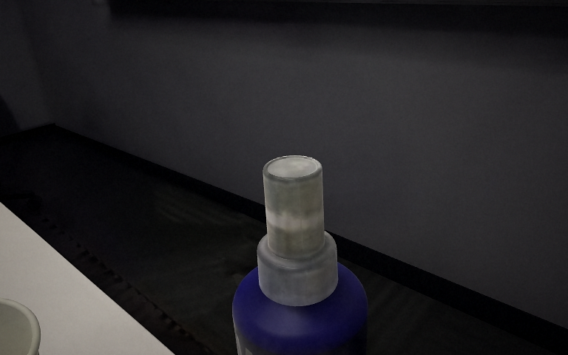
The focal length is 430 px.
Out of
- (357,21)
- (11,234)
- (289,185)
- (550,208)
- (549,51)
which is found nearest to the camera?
(289,185)

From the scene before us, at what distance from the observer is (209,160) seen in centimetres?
195.1

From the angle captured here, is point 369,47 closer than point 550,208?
No

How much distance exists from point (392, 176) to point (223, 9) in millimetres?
838

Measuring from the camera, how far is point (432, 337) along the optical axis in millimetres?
1232

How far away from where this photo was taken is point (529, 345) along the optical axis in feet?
3.899

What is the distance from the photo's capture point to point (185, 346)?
1.251 m

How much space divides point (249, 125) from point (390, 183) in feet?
2.020

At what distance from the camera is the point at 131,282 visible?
1.528 meters

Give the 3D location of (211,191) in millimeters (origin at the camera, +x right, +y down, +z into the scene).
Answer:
(-340, 67, 2029)

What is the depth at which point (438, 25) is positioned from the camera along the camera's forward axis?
1065mm

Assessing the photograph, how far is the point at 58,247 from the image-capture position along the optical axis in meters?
1.752

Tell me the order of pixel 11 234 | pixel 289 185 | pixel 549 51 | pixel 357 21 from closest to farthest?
pixel 289 185 < pixel 11 234 < pixel 549 51 < pixel 357 21

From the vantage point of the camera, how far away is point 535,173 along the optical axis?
3.401 feet

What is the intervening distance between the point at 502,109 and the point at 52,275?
3.284 ft

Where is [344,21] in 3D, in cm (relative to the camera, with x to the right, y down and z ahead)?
(17.2, -44.3, 123.7)

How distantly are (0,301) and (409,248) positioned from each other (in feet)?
4.246

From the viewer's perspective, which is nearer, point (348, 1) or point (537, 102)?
point (537, 102)

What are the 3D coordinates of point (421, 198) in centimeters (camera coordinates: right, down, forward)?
(40.4, 6.2, 127.4)

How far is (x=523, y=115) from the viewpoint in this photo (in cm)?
100.9

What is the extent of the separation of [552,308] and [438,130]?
54.5 cm

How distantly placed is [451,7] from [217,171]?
1212 millimetres
